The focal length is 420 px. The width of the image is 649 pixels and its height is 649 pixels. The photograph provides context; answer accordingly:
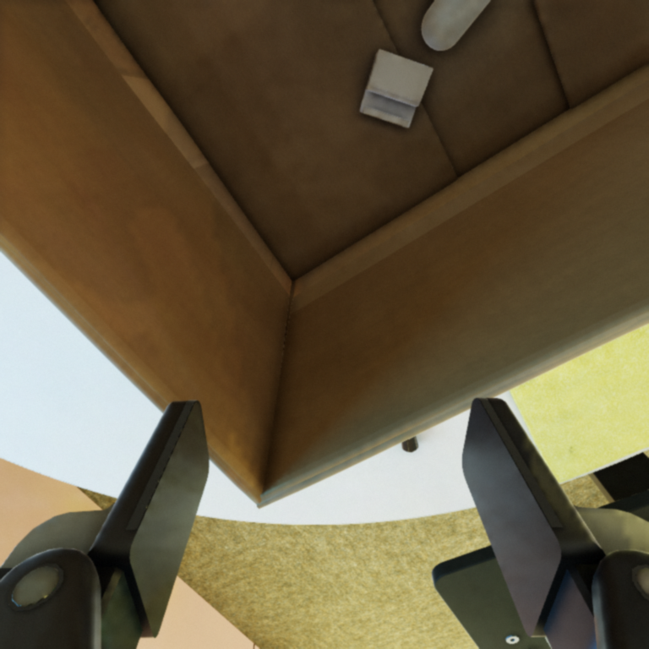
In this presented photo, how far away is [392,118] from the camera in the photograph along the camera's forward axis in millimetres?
333

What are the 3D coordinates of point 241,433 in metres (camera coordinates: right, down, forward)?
(-0.036, 0.047, 0.180)

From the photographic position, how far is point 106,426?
491mm

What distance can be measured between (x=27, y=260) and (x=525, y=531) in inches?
5.92

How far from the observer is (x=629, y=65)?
32.3cm

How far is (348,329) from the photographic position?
23.6 centimetres

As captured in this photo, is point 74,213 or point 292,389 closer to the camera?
point 74,213

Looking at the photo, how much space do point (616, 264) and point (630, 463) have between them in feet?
2.128

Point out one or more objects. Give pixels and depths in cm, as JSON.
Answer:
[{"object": "bracket", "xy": [401, 84], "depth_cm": 31.6}]

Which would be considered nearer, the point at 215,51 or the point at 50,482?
the point at 215,51

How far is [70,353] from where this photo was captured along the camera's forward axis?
0.449 m

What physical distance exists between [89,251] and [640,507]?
65.1 centimetres

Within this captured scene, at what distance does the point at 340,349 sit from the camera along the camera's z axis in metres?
0.225

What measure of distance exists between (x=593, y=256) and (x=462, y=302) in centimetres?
5.4

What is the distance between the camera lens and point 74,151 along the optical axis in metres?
0.177

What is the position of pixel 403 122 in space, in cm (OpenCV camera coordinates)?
(6.3, -16.2, 33.4)

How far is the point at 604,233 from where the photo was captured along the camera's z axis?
17.4 cm

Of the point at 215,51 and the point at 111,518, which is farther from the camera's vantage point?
the point at 215,51
